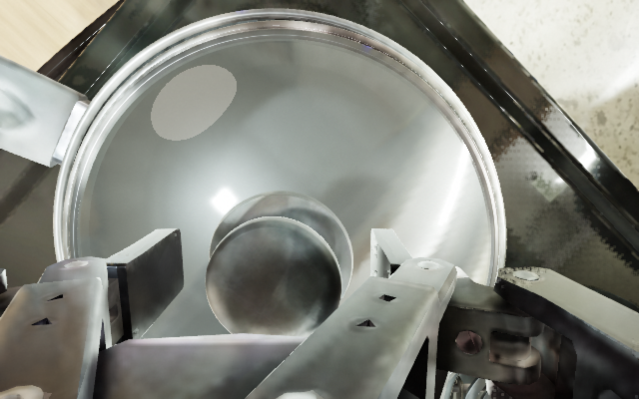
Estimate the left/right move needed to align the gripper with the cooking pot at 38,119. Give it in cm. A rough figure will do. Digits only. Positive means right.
-10
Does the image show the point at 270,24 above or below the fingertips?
above
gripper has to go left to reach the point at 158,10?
yes
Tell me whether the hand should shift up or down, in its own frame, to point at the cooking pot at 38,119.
up
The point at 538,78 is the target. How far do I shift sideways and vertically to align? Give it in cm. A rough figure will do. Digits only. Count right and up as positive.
(+19, +8)
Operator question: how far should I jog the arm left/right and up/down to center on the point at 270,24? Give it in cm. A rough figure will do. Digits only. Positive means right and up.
(+0, +8)
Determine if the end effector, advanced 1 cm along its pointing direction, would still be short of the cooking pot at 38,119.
yes
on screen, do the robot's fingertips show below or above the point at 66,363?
above
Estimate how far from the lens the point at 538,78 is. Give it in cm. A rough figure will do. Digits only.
30
